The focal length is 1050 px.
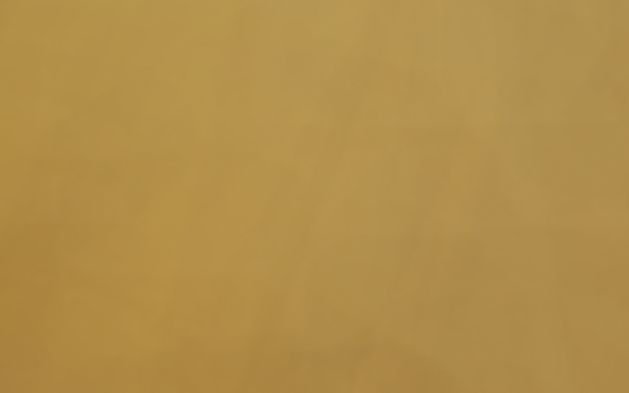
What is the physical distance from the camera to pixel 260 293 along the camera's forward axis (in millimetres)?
109

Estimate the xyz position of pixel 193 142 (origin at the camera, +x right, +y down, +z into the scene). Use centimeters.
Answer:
(-1.4, -0.6, 11.7)

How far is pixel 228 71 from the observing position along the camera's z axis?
0.12 metres

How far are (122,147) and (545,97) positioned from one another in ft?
0.16

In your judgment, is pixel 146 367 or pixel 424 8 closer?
pixel 146 367

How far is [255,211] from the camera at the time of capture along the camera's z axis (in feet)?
0.37

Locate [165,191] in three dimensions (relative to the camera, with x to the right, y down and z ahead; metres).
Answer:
(-0.016, -0.001, 0.114)

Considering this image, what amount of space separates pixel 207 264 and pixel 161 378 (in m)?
0.01

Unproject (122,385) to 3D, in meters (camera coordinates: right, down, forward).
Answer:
(-0.019, 0.019, 0.104)

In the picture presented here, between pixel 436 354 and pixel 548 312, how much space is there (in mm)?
13

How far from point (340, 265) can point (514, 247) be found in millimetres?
19

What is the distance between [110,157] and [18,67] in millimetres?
17

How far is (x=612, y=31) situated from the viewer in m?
0.13

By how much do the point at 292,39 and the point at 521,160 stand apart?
0.03m

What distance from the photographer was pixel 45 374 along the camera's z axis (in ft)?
0.34

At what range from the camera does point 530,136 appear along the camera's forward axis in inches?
4.68

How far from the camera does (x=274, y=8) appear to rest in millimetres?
126

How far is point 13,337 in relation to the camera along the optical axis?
10.6cm

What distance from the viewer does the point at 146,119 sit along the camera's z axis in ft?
0.39
